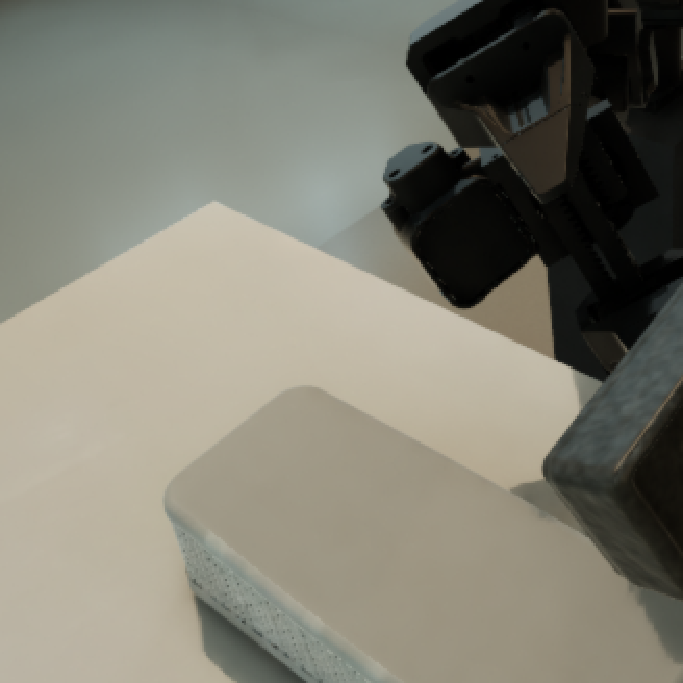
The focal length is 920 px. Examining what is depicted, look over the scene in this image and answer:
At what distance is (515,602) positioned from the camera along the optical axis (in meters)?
0.339

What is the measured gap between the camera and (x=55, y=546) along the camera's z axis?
1.641 ft

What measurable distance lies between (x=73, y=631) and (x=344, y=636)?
165 millimetres

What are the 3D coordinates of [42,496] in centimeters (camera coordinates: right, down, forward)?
(-15.3, 8.0, 52.9)

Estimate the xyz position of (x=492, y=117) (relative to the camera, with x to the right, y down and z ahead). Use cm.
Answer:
(5.5, -8.1, 32.5)

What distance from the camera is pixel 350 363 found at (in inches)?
21.94

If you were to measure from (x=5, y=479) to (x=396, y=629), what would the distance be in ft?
0.935

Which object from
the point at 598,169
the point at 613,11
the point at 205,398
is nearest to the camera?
the point at 598,169

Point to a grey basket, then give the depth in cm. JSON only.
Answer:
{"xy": [396, 561], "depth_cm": 36.6}

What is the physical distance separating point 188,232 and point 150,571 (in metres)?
0.305

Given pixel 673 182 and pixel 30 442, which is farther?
pixel 673 182

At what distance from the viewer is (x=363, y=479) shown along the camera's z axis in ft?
1.319

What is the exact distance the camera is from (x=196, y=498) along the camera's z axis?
0.416 meters

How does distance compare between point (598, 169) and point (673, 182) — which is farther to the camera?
point (673, 182)

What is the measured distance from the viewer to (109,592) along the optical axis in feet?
1.541

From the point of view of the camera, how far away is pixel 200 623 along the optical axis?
0.443 m

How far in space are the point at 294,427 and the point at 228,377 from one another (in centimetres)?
14.4

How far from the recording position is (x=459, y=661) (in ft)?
1.076
